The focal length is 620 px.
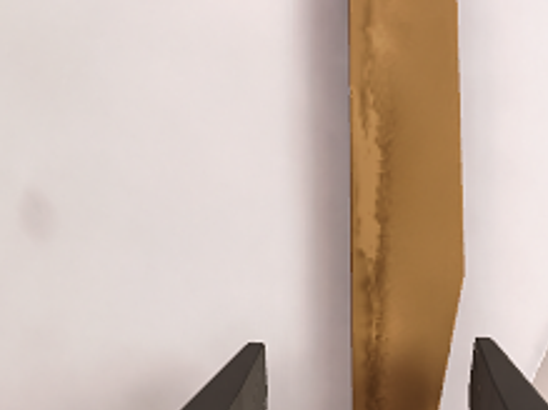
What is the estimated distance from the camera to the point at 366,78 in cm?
10.7

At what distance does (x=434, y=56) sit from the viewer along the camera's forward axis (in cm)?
10.4

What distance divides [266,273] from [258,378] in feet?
0.08

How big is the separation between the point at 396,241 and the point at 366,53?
35mm

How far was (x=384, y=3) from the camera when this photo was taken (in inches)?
4.06

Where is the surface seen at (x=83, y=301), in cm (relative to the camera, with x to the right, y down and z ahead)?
(-3.6, 1.8, 13.7)

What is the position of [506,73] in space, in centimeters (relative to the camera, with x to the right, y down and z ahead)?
(4.6, -2.5, 11.2)

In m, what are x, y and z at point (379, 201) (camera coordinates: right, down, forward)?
(0.020, -0.001, 0.113)

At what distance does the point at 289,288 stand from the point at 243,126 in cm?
3.4

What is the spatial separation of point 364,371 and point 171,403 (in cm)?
4.3

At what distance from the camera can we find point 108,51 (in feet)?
0.40

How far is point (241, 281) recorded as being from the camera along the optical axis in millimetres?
131

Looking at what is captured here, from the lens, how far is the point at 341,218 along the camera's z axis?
0.410ft

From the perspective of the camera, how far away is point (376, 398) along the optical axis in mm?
123

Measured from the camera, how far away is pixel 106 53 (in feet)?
0.41

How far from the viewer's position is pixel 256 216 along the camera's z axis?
0.418 feet
